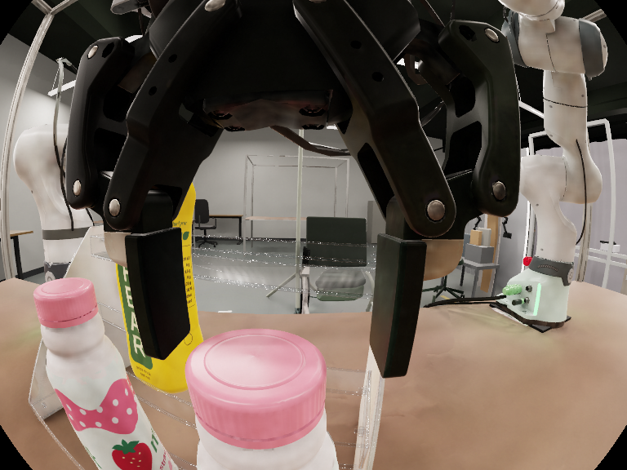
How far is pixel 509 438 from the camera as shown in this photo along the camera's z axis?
157mm

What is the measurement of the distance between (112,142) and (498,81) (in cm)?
12.6

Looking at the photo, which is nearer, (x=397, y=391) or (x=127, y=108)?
(x=127, y=108)

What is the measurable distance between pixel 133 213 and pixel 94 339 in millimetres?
102

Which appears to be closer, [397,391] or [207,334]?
[397,391]

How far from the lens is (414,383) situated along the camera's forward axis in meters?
0.300

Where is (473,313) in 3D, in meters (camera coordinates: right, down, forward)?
(0.400, 0.197, 0.524)

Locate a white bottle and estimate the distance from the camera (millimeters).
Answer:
(87, 397), 74 millimeters

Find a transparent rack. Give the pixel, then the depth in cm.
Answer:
(211,258), 19.2 cm

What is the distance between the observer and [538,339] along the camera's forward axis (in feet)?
1.134

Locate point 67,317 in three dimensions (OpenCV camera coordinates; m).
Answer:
(-0.121, 0.041, 0.077)

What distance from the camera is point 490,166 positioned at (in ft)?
0.158

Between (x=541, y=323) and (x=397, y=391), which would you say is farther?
(x=541, y=323)

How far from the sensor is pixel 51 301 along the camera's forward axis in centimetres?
7.1

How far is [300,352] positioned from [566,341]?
621 mm

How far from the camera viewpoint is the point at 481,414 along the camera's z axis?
0.210m

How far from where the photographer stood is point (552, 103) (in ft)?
0.973

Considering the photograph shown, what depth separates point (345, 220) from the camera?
1.910 m

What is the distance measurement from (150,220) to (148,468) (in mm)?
178
